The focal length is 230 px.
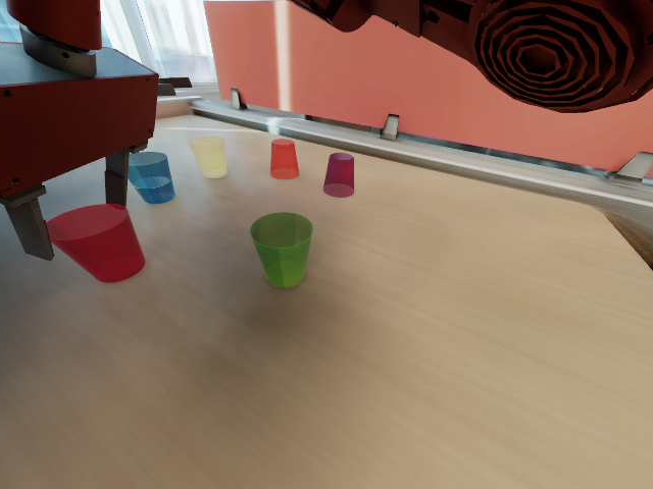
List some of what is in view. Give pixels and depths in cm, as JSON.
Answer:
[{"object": "green plastic cup", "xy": [277, 251], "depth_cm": 26.2}, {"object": "purple plastic cup", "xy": [342, 187], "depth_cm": 52.1}, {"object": "orange-red plastic cup", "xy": [279, 168], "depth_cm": 58.0}, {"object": "yellow plastic cup", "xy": [208, 157], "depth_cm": 54.0}, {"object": "dark red plastic cup", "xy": [107, 238], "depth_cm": 27.6}, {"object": "blue plastic cup", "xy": [147, 176], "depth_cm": 43.2}]

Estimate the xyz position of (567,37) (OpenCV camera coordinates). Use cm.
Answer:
(7.0, -5.9, 6.3)

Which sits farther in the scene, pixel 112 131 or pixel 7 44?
pixel 112 131

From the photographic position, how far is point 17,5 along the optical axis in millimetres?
151

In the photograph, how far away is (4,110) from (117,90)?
89mm

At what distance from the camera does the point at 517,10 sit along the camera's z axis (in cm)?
6.8

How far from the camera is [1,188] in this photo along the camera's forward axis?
16.6 cm

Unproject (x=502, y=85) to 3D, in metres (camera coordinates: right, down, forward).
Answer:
(0.078, -0.069, 0.097)

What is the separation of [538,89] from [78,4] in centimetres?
27.0

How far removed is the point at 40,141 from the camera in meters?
0.175

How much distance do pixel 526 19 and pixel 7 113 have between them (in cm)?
26.7

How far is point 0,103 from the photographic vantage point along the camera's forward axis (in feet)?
0.473

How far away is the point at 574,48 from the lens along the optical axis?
6.6 centimetres

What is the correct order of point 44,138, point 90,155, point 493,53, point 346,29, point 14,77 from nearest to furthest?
point 493,53 → point 346,29 → point 14,77 → point 44,138 → point 90,155

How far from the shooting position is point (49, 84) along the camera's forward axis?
0.163m

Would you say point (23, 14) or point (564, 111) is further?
point (23, 14)

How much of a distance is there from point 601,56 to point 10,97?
0.281 meters

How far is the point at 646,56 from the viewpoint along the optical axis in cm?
5.7
